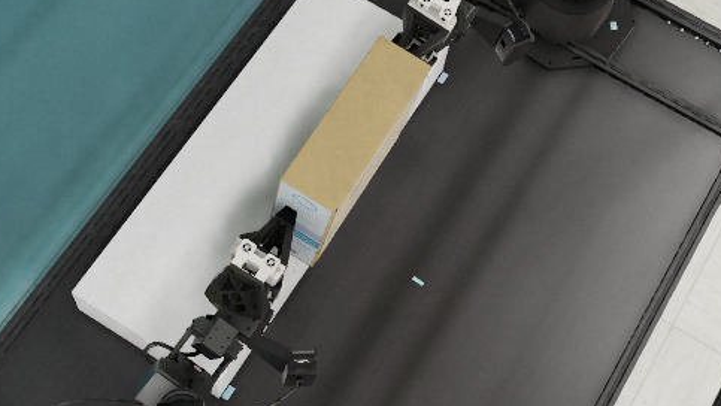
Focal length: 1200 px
camera depth of the brown cardboard box at (351, 147): 132 centimeters
pixel (694, 305) camera distance: 239 centimeters
estimated depth of pixel (67, 170): 143 centimeters
pixel (176, 314) or pixel (657, 18) farther away: pixel (657, 18)
camera range to pixel (102, 260): 148 centimeters
depth of pixel (330, 278): 156 centimeters
